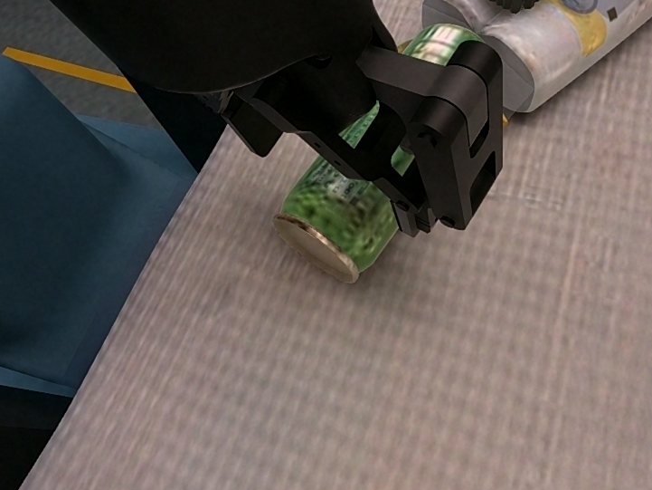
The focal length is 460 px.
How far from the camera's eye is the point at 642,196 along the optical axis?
245 millimetres

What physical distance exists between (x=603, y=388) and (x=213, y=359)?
0.633 feet

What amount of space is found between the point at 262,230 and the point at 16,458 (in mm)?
288

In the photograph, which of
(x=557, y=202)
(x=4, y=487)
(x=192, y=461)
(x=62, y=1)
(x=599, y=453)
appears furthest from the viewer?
(x=4, y=487)

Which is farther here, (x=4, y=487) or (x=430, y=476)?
(x=4, y=487)

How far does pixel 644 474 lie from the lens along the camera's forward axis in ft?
0.635

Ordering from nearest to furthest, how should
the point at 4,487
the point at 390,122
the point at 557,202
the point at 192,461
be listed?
the point at 390,122 < the point at 192,461 < the point at 557,202 < the point at 4,487

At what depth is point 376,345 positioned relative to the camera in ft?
0.775

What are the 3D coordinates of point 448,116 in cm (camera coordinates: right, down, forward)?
(2.7, -2.9, 10.2)

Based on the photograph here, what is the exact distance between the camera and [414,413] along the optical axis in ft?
0.719

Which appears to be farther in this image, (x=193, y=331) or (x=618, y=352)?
(x=193, y=331)

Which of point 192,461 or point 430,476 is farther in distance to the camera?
point 192,461

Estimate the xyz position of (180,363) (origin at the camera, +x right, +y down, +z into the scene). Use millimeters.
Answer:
(-79, 64, 249)

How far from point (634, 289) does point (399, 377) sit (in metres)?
0.125

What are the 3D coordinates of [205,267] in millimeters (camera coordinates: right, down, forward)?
(-71, 13, 271)

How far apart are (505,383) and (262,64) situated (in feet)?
0.617

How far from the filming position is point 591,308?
0.225m

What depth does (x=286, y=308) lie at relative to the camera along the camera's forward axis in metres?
0.253

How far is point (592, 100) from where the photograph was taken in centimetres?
27.5

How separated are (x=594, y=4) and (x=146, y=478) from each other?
34.1 centimetres

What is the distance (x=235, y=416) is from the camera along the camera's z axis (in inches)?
9.17

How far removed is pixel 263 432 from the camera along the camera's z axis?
0.746ft

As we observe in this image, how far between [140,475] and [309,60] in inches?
8.51
